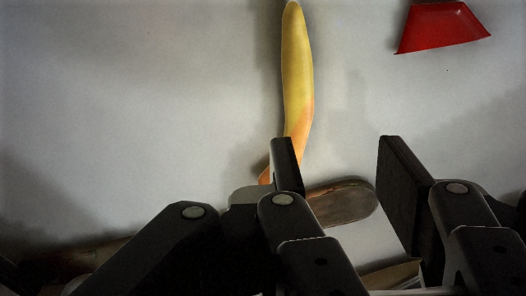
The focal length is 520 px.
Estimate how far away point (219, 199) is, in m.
0.277
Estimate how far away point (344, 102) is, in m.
0.229
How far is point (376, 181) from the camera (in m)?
0.170
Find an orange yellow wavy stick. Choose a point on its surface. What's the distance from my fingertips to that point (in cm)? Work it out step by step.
Where the fingertips would meet: pixel (332, 163), depth ~ 16.9 cm
Orange yellow wavy stick: pixel (302, 103), depth ~ 21.9 cm
Forward = object depth - fingertip depth = 21.9 - 16.9 = 5.0 cm
Right of the fingertips ~ -0.6 cm
Down from the fingertips ~ -2.4 cm
Straight-line distance = sqrt(forward**2 + right**2 + down**2) = sqrt(5.0**2 + (-0.6)**2 + (-2.4)**2) = 5.6 cm
